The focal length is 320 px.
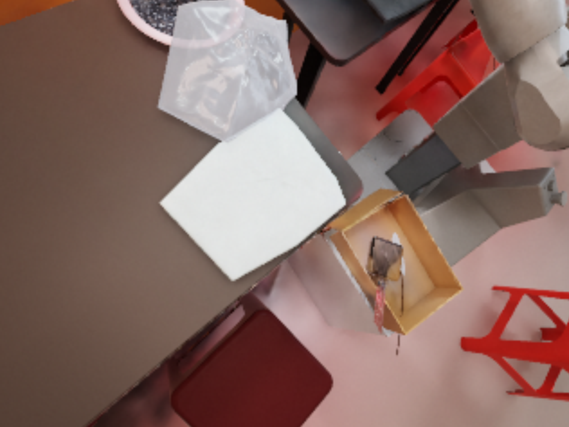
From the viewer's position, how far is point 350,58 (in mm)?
647

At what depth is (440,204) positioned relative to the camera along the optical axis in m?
0.958

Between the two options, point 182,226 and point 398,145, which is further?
point 398,145

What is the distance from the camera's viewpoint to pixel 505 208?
0.866m

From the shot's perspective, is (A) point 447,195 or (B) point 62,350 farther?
(A) point 447,195

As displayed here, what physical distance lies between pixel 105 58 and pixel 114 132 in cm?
11.9

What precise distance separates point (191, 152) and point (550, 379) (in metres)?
1.632

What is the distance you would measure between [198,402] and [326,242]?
0.463 m

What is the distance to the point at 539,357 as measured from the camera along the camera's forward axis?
0.977 m

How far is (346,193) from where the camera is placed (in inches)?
22.03

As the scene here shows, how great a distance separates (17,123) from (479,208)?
1058mm

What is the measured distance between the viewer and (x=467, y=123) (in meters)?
0.775

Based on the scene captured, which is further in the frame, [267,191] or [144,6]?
[144,6]

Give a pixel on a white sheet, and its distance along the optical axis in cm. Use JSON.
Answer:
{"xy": [265, 199], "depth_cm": 51.4}

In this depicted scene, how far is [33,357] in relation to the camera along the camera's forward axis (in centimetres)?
41.5

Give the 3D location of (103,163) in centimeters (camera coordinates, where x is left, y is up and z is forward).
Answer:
(24.7, 6.5, 50.1)

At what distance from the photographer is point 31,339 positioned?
1.382ft

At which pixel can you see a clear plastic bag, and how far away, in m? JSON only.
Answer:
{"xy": [209, 65], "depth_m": 0.534}

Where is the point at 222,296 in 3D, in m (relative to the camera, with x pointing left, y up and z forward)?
(0.085, -0.125, 0.474)
